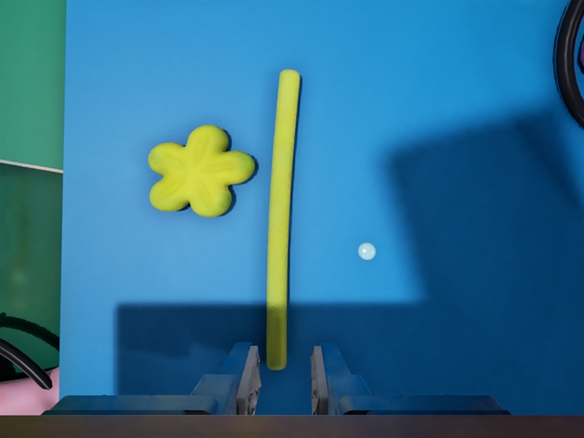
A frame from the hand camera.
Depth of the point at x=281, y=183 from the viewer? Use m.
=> I'd estimate 0.173 m.
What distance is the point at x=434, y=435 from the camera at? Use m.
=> Roughly 0.072 m from the viewpoint.
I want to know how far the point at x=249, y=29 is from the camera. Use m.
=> 0.178 m.
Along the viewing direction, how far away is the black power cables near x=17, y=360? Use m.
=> Around 0.186 m.
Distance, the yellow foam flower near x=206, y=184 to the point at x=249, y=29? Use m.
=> My estimate is 0.053 m.
